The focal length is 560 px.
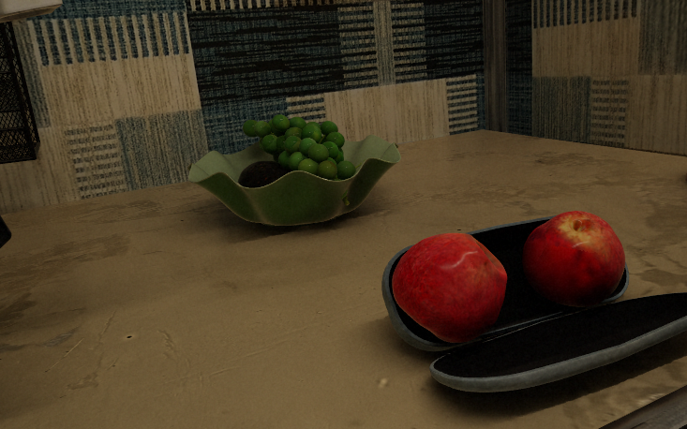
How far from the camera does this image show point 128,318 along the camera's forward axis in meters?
0.39

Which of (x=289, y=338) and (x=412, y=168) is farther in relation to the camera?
(x=412, y=168)

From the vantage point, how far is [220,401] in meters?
0.29

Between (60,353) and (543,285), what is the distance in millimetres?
298

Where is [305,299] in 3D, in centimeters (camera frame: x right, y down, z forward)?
(-2.7, 6.0, 39.8)

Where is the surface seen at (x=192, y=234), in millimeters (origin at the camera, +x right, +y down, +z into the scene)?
(-154, 21, 570)

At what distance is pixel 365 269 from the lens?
1.451 ft

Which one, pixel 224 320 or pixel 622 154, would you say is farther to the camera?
pixel 622 154

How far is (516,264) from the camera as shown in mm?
357

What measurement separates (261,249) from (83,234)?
228 millimetres

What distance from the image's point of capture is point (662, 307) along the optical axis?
1.062 ft

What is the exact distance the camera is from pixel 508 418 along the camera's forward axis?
257mm

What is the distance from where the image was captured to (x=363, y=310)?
373 mm

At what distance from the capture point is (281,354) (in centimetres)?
32.7

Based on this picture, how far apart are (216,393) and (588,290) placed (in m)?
0.21

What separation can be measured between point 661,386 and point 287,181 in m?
0.33

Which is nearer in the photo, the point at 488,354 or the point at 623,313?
the point at 488,354
